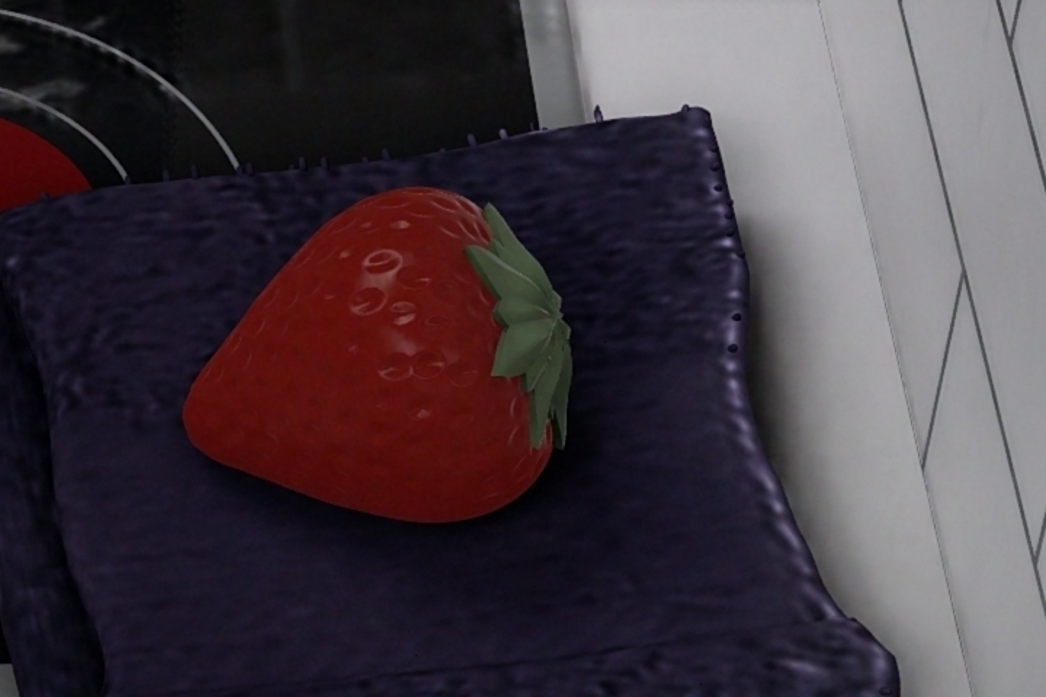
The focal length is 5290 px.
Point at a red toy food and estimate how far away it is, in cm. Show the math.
Pixel: (413, 365)
Opposite edges: (280, 270), (529, 487)
Span in pixels = √((529 - 280)² + (487 - 270)²) = 330 px
Real span ≈ 4.0 cm
Depth = focal length × real span / span in pixels = 5290 × 4.0 / 330 = 64.1 cm
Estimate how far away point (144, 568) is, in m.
0.639
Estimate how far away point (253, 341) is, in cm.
63.6
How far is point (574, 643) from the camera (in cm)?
63.5
